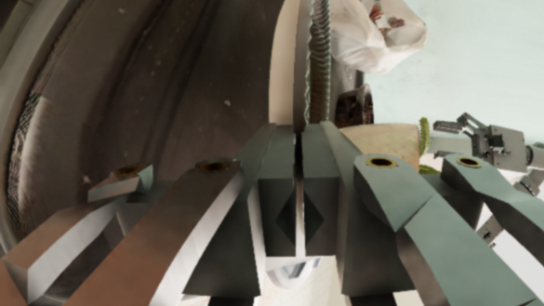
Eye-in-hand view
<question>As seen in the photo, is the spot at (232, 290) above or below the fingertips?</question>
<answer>Below</answer>
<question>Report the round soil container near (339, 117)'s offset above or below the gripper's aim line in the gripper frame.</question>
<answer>53 millimeters down</answer>
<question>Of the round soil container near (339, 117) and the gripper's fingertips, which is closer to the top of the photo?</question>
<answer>The round soil container near (339, 117)</answer>
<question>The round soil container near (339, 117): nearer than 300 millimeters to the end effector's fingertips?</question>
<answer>No</answer>
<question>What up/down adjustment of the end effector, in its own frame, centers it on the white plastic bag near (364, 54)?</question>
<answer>61 millimeters up</answer>
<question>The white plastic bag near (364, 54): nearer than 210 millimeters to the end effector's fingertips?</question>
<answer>No</answer>
